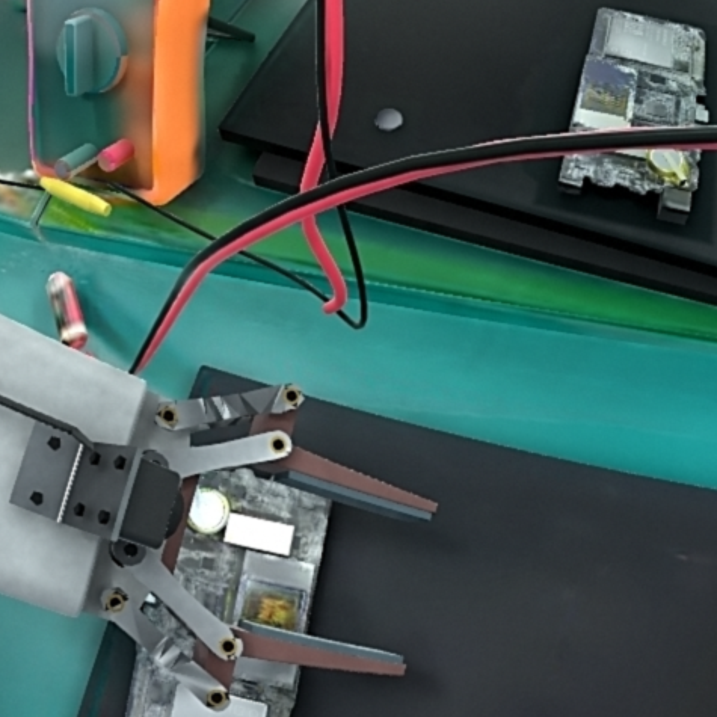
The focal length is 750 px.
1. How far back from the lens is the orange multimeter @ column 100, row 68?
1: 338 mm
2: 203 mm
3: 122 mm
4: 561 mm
1
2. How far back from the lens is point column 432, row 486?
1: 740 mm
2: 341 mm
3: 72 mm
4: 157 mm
2
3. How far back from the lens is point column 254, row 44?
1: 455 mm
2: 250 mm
1
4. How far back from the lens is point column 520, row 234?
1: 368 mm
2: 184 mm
1
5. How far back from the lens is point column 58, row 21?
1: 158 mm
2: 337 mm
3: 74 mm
2
